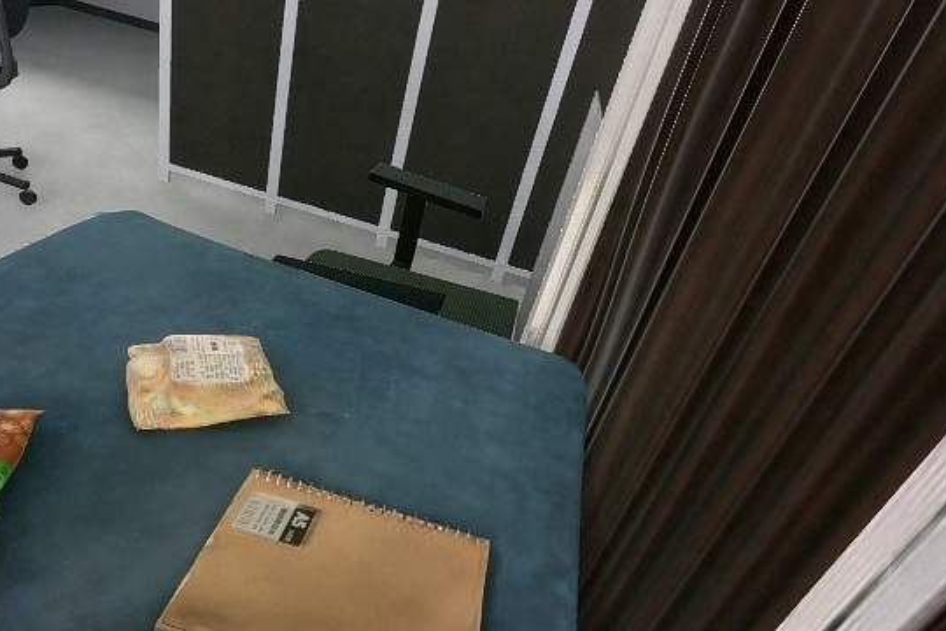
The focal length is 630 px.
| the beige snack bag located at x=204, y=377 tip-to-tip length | 0.13 m |
